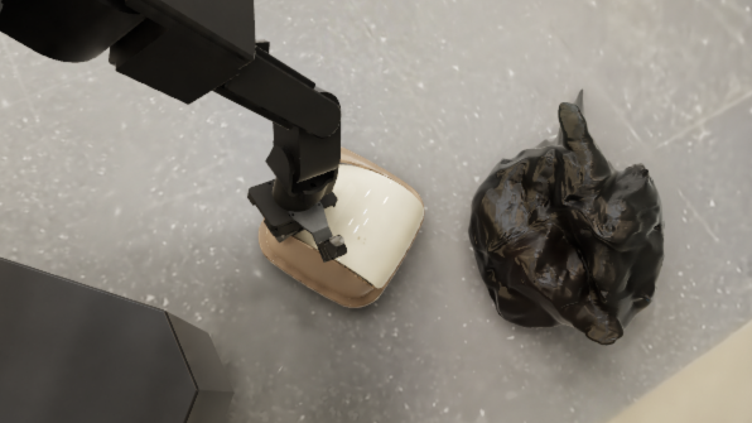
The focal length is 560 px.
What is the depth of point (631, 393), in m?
0.81
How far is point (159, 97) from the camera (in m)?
0.92
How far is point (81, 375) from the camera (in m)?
0.54
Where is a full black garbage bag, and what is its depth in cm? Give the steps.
Pixel: (540, 230)
Edge pixels: (505, 158), (634, 317)
Apparent span = √((634 - 505)² + (317 - 158)²) = 205 px
Physical span ≈ 28.2 cm
Distance from the camera = focal length × physical span / apparent span = 560 × 28.2 / 205 = 77.0 cm
